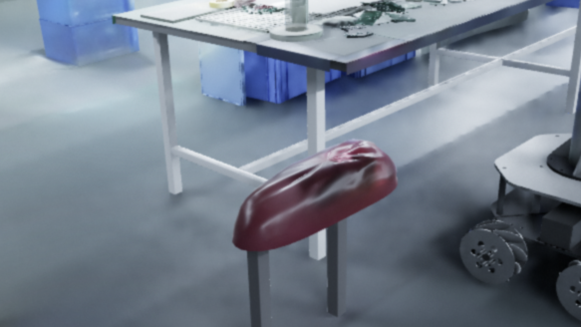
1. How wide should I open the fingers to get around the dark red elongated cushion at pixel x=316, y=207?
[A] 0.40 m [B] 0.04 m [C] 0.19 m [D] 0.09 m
C
